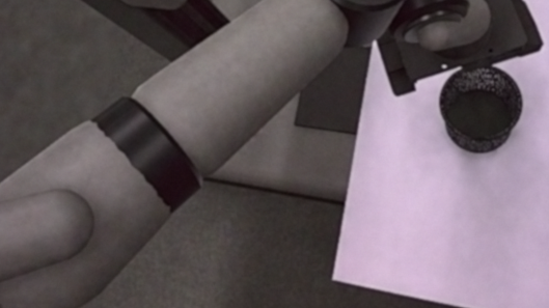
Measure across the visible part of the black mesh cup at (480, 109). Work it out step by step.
Physical size ≈ 8.9 cm
Opposite edges: (441, 114), (522, 105)
Size in the image = √((522 − 441)² + (114 − 105)²) = 81 px
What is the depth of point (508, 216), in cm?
69.4
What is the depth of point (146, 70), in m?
1.62
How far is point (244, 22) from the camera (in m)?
0.31
